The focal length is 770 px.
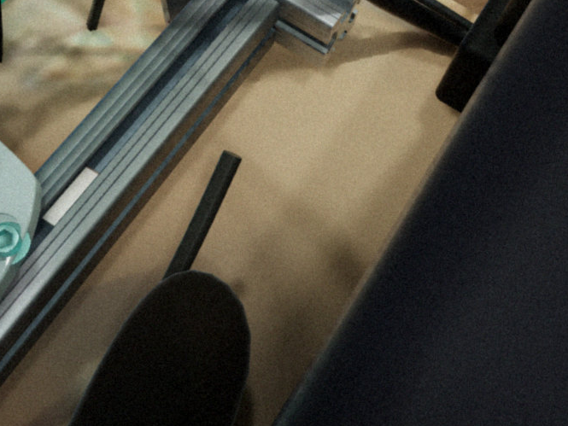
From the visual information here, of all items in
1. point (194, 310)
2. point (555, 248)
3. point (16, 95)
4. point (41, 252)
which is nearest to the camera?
point (555, 248)

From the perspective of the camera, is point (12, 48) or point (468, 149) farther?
point (12, 48)

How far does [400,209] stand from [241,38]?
0.391 ft

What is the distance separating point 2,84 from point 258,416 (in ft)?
0.693

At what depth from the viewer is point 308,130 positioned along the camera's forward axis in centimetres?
40.9

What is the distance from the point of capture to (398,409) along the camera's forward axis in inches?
5.90

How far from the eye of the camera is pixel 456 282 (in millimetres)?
162

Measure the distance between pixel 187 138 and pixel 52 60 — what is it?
0.088m

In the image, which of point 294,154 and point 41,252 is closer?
point 41,252

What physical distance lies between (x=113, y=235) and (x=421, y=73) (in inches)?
7.59

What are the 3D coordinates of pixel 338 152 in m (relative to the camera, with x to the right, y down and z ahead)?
(0.029, -0.032, 0.405)

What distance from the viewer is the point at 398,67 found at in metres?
0.430

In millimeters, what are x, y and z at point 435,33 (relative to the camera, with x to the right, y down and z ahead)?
(86, -102, 428)

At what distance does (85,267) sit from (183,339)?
98 mm

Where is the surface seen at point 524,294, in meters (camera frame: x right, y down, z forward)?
(0.051, 0.017, 0.160)

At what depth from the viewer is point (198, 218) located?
299 mm

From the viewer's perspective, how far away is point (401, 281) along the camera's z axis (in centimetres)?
16.8

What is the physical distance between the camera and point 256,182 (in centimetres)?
39.4

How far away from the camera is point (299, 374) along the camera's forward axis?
0.359 m

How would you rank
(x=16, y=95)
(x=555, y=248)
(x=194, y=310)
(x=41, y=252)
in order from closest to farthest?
(x=555, y=248)
(x=194, y=310)
(x=41, y=252)
(x=16, y=95)

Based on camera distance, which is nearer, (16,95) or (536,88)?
(536,88)

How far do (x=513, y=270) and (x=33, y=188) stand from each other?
0.222 meters

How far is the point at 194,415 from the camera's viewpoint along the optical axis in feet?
0.877
